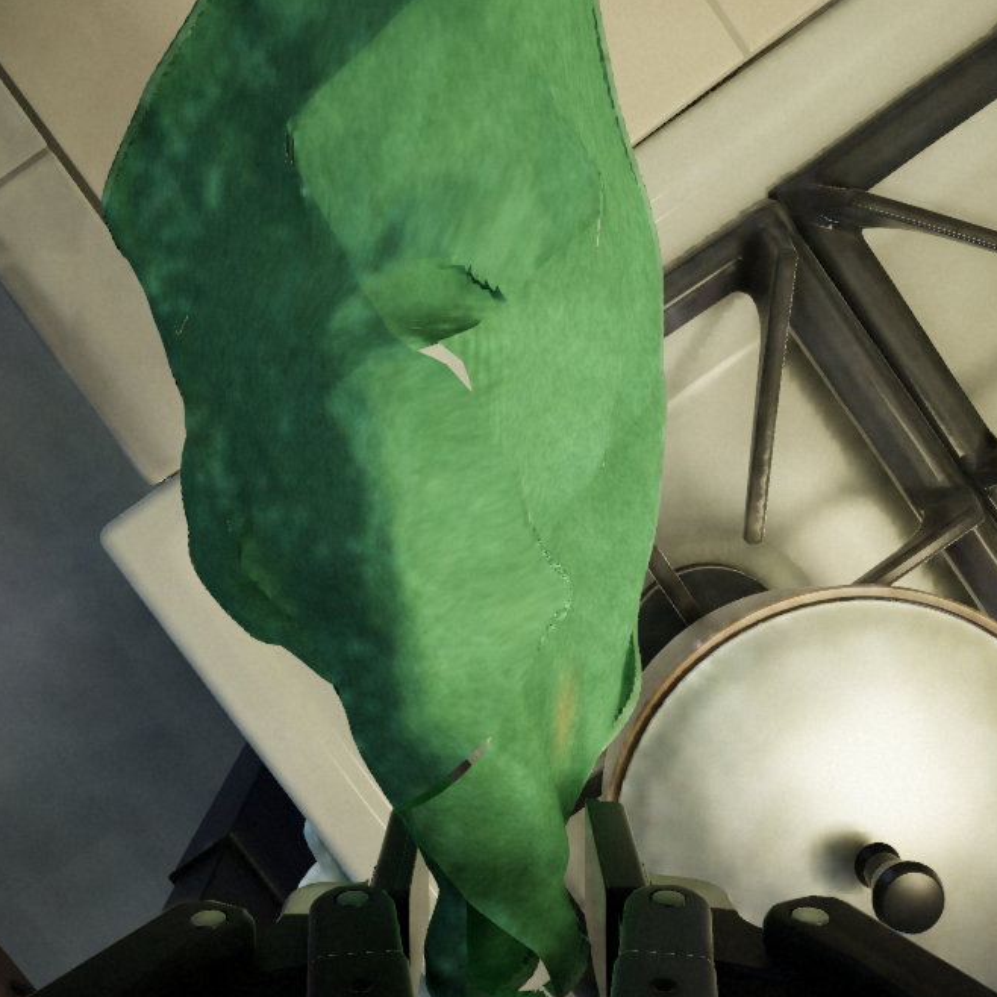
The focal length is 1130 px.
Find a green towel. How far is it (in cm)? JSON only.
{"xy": [432, 526], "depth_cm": 15.5}
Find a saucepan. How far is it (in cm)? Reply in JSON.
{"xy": [675, 655], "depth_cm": 37.2}
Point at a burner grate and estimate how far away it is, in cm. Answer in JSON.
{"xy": [799, 306], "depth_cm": 42.1}
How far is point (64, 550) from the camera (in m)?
1.33
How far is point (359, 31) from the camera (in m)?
0.19
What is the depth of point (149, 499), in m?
0.42
